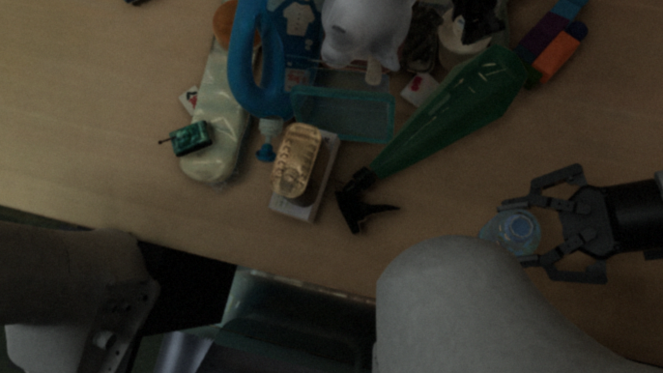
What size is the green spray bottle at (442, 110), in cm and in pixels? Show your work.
True size ≈ 20.5 cm
Edge pixels: (390, 140), (523, 66)
Apparent size = √((523 - 390)² + (140 - 66)²) = 152 px
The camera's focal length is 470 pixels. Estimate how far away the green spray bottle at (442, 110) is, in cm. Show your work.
Distance from the camera = focal length · true size / apparent size = 470 · 20.5 / 152 = 63.4 cm
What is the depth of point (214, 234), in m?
0.685
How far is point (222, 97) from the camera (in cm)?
71.3
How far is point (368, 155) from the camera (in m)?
0.695
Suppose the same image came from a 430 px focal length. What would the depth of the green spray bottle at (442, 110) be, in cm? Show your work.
Distance from the camera = focal length · true size / apparent size = 430 · 20.5 / 152 = 58.0 cm
